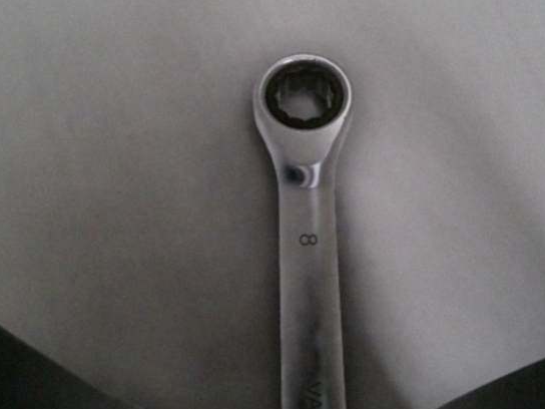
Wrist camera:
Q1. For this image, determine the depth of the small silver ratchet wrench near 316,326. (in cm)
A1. 9 cm

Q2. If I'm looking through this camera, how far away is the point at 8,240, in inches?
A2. 4 in

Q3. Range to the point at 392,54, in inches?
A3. 5 in

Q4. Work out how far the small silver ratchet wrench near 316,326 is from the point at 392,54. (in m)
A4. 0.06 m

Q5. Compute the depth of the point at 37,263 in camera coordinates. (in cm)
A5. 11 cm

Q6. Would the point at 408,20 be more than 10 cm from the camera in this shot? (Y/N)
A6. Y

